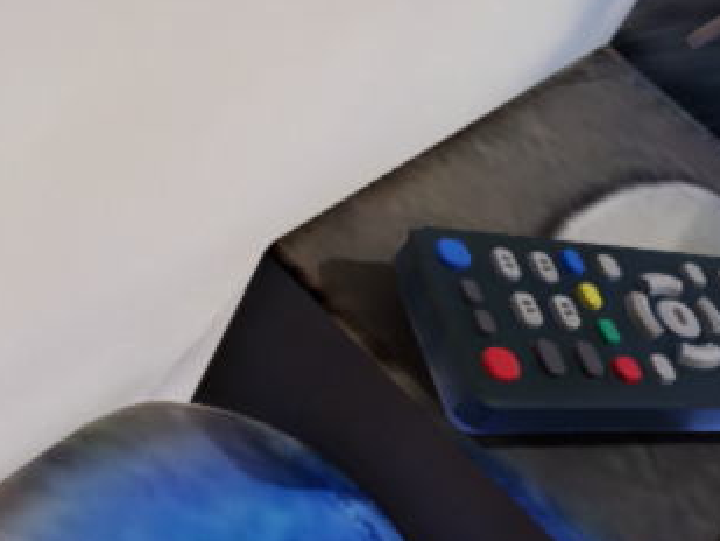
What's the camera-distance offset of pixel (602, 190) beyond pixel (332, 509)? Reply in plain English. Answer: Roughly 8.2 cm.
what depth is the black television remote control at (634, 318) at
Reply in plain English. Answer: Close to 23.6 cm.
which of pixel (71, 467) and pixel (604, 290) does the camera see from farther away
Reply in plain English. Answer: Pixel (604, 290), it's more distant.
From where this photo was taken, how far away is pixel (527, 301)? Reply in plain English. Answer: It's about 22.3 cm away.
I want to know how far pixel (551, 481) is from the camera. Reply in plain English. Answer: Roughly 21.8 cm from the viewpoint.
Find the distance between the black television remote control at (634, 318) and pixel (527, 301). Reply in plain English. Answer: approx 2.8 cm
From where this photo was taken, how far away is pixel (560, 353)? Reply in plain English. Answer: Its depth is about 21.9 cm.
